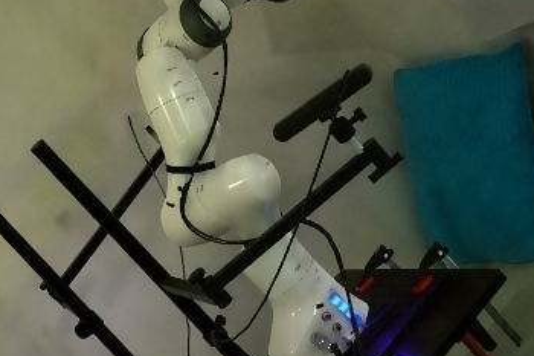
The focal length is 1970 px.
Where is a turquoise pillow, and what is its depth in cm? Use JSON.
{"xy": [450, 148], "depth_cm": 442.9}
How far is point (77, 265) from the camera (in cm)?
393.2
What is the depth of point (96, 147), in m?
4.312
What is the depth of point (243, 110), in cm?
449.8
